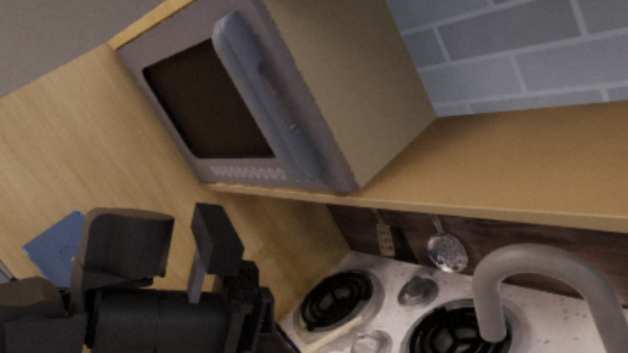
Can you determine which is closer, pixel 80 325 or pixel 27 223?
pixel 80 325

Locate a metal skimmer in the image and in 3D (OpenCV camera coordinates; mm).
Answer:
(441, 245), at (153, 82, 649)

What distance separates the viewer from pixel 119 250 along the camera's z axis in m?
0.416

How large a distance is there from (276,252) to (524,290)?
33.1 centimetres

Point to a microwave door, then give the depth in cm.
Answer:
(193,87), 55.0 cm

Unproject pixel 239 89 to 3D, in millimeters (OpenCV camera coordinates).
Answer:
(-59, -69, 411)

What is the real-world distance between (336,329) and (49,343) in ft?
1.214

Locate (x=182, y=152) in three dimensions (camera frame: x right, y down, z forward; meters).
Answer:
(-0.169, -0.031, 0.669)

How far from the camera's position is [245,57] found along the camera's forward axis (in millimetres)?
402

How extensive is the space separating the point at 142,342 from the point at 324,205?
430mm

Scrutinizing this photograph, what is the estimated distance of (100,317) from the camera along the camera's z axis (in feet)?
1.353

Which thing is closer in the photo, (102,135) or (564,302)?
(564,302)

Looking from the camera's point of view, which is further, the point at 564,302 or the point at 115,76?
the point at 115,76

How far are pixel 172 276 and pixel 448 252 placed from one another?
0.345 meters

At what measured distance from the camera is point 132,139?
0.638m

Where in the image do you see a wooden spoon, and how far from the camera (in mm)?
[331,339], 659 mm

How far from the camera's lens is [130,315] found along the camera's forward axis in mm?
423

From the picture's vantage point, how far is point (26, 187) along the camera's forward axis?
0.571 meters

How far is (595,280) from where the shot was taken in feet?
1.104

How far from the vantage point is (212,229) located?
430 millimetres
